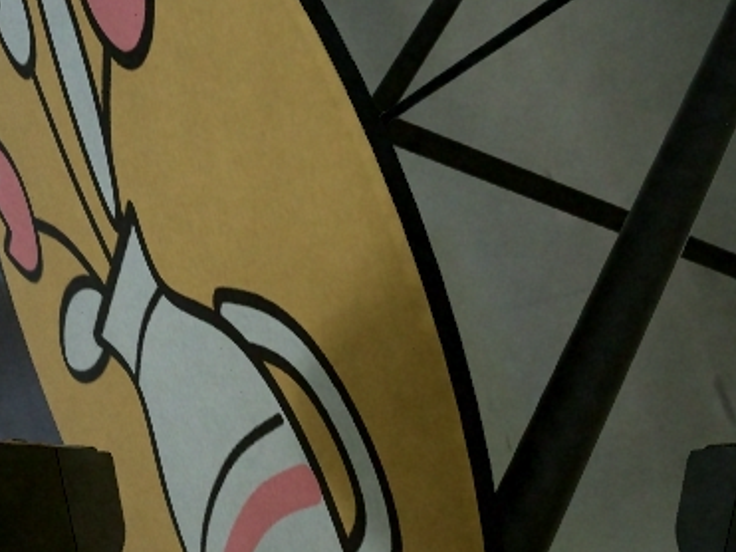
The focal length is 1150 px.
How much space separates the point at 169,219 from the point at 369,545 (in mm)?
50

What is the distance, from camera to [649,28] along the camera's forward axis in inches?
40.61

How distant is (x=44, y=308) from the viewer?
220 millimetres

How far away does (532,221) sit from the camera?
1267 mm

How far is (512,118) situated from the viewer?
1.240 meters

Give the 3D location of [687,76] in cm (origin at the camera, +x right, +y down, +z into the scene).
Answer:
(28.4, -17.7, 101.1)

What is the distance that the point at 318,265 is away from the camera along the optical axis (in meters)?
0.118

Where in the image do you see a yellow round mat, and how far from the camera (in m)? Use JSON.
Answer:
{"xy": [350, 503], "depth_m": 0.130}

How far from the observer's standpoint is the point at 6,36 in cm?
18.6

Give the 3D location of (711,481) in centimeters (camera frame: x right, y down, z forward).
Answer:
(3.2, 1.9, 10.7)

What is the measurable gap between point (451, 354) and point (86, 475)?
0.035 meters

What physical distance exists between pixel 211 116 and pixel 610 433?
119.0 cm

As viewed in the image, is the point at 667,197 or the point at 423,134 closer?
the point at 667,197

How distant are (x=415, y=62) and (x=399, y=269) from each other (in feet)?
2.485

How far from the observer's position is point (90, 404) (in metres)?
0.213

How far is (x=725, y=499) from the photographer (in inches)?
4.01

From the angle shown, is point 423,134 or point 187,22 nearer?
point 187,22

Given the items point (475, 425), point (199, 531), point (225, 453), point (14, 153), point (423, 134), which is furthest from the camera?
point (423, 134)
